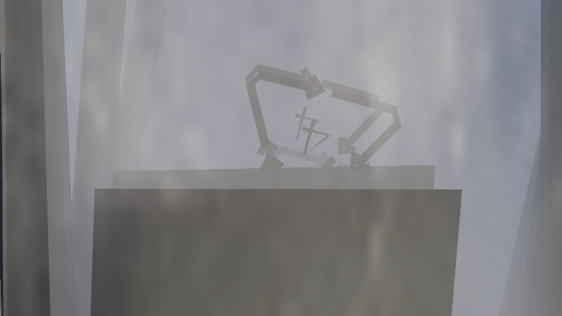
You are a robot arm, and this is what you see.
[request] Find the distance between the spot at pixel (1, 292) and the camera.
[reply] 6.1 cm.
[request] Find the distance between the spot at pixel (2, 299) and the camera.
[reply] 6.2 cm.
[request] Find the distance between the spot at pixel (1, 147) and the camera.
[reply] 6.1 cm.
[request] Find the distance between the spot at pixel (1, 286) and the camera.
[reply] 6.1 cm.
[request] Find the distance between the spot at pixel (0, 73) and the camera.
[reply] 6.0 cm.
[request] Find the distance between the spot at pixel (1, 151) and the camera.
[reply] 6.1 cm.
